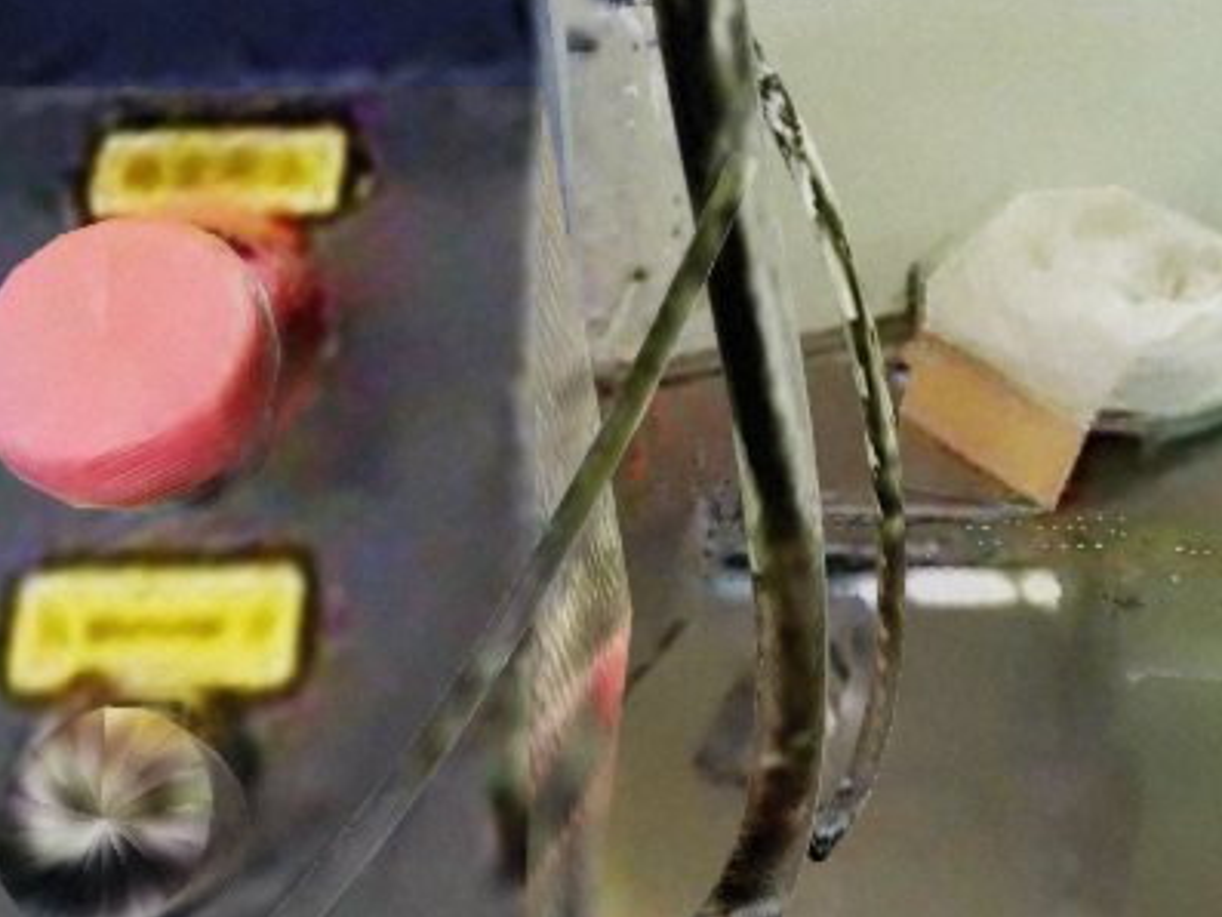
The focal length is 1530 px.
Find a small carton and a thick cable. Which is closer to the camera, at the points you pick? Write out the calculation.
Small carton: at (955, 450), depth ~ 149.3 cm
Thick cable: at (721, 72), depth ~ 19.5 cm
Depths: 19.5 < 149.3
Closer to the camera: thick cable
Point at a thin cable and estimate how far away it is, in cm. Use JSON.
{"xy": [500, 635], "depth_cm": 17.4}
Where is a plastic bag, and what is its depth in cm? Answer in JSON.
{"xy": [1140, 315], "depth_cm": 149.6}
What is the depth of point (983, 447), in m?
1.504
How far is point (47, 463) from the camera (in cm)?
19.3
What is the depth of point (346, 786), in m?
0.205
